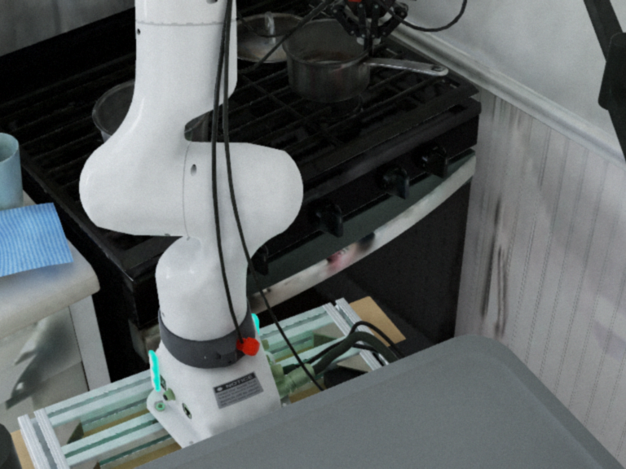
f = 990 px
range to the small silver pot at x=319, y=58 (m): 1.79
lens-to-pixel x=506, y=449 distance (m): 1.07
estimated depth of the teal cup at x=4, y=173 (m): 1.52
